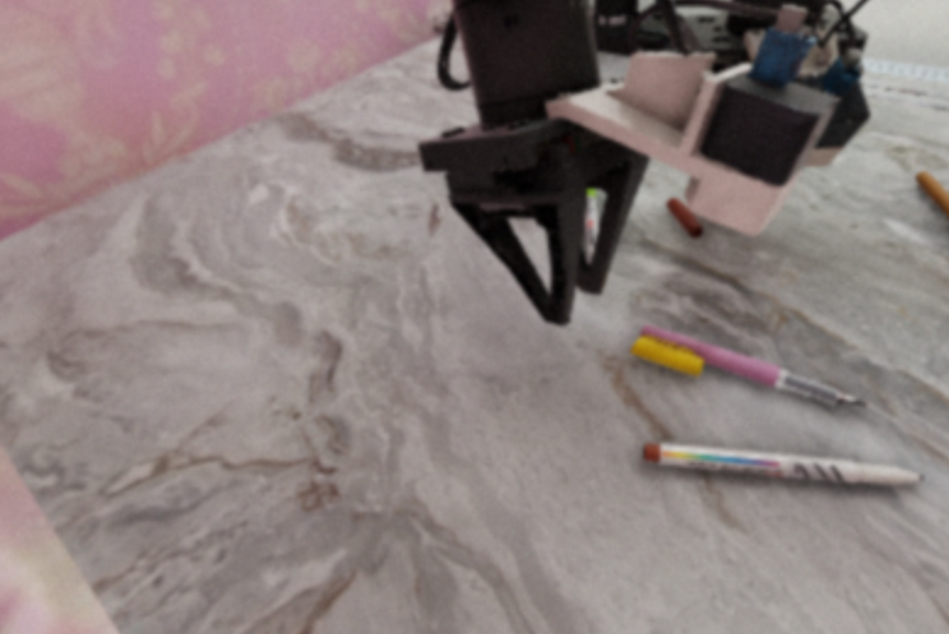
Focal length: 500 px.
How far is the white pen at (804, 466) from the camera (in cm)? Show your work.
True span ~ 13.1 cm
Endpoints: (643, 452), (924, 478)
Span in pixels = sqrt((924 - 643)**2 + (478 - 452)**2) = 282 px
Depth = focal length * true span / span in pixels = 500 * 13.1 / 282 = 23.2 cm
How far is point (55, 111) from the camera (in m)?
0.50
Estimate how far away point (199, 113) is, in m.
0.60
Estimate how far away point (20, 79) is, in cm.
46.8
